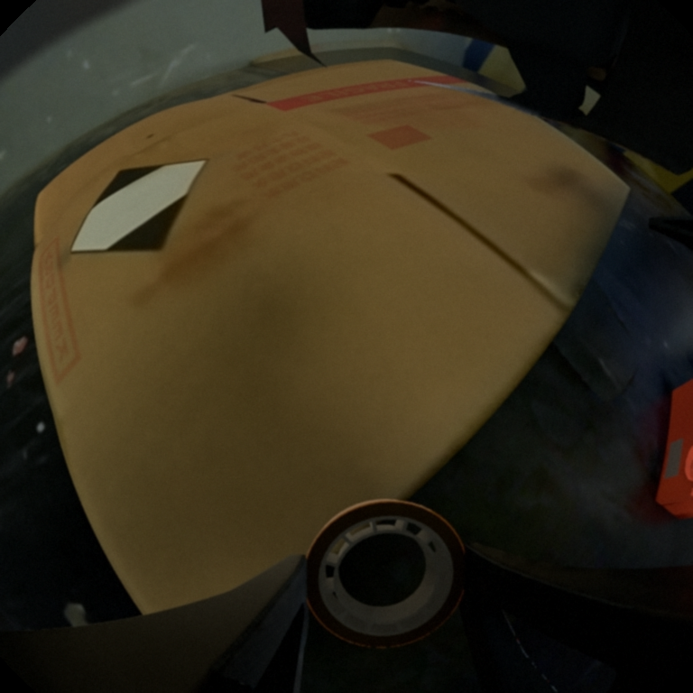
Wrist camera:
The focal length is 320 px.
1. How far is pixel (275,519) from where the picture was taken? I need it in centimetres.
Close to 12 cm.
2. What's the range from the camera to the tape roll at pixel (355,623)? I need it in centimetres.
Its depth is about 6 cm.
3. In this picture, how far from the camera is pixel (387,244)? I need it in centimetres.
Close to 17 cm.
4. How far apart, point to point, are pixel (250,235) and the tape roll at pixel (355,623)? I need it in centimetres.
Best guess: 19 cm.
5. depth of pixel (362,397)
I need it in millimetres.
That's 140 mm.
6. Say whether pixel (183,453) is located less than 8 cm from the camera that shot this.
nope
